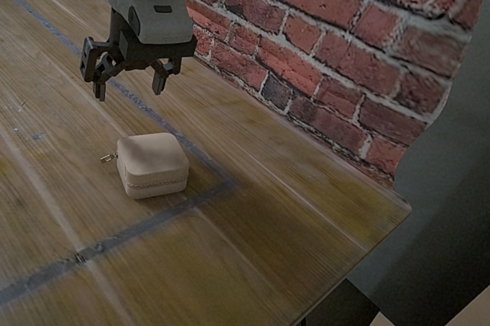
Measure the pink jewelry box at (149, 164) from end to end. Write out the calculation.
Actual size ≈ 11.0 cm
Opposite edges: (118, 170), (187, 157)
Size in the image = √((187 - 118)² + (170 - 157)²) = 70 px
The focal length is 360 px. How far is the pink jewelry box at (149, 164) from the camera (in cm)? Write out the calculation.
Distance from the camera = focal length × actual size / size in the image = 360 × 11.0 / 70 = 56.6 cm
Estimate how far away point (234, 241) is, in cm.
53.0
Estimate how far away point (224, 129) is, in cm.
75.4
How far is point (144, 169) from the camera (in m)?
0.538
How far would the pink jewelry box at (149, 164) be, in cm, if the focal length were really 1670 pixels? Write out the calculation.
Distance from the camera = focal length × actual size / size in the image = 1670 × 11.0 / 70 = 262.4 cm
